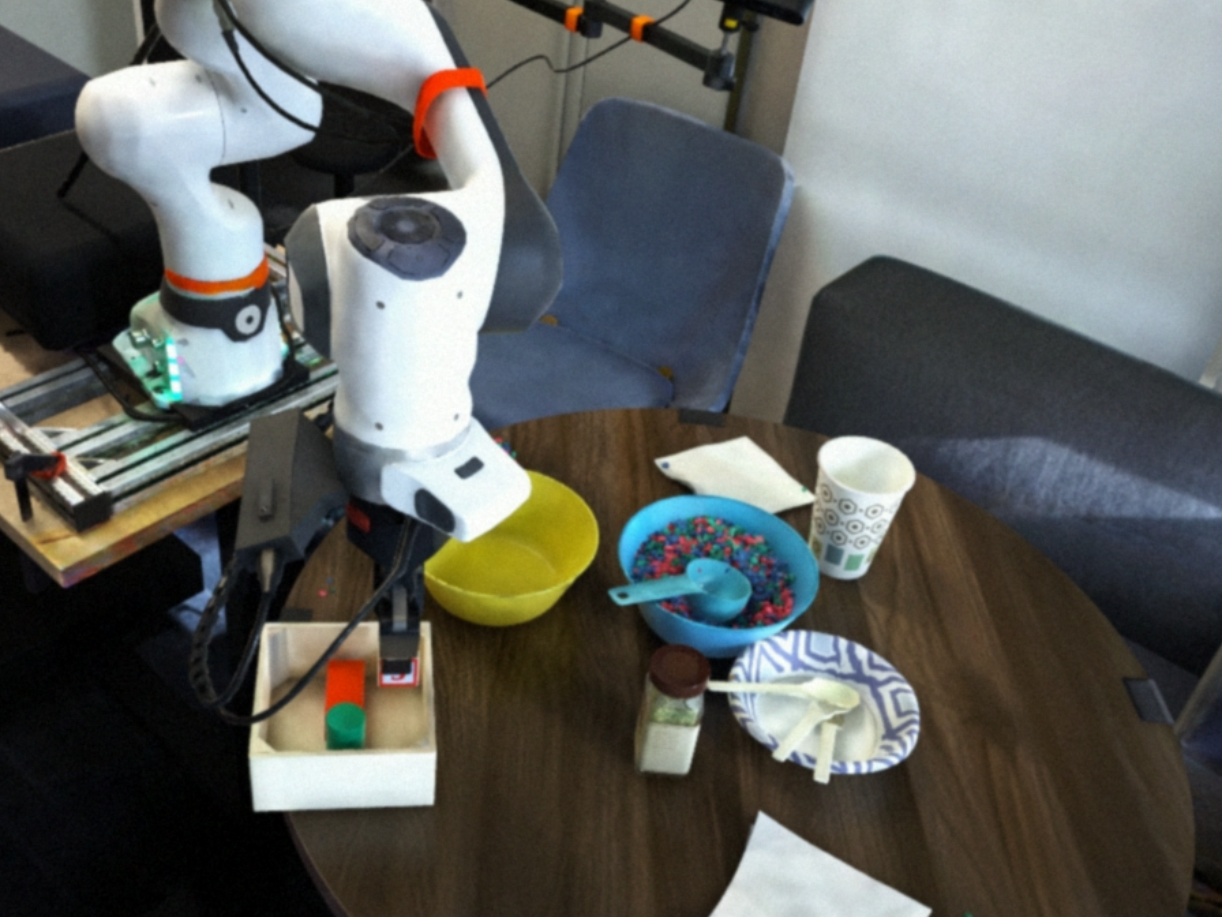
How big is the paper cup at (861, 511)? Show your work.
True size ≈ 13.3 cm
Endpoints: (854, 578), (869, 438)
Size in the image = sqrt((869 - 854)^2 + (578 - 438)^2) = 141 px
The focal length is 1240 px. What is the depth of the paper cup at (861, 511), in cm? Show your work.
Depth = focal length * true size / size in the image = 1240 * 13.3 / 141 = 117.0 cm
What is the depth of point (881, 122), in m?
2.512
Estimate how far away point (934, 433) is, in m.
2.226
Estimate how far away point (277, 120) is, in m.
1.279
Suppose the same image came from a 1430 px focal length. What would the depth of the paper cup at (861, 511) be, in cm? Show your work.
Depth = focal length * true size / size in the image = 1430 * 13.3 / 141 = 134.9 cm
